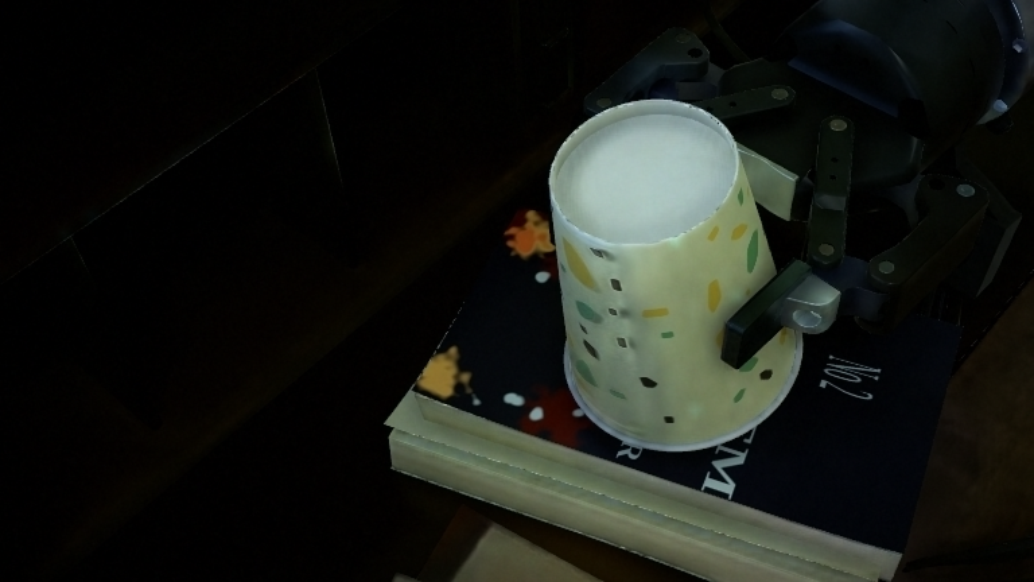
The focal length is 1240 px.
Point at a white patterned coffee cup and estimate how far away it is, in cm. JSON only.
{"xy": [675, 251], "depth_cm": 37.4}
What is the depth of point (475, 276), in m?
0.59
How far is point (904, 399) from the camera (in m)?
0.47
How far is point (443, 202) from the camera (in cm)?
61.6
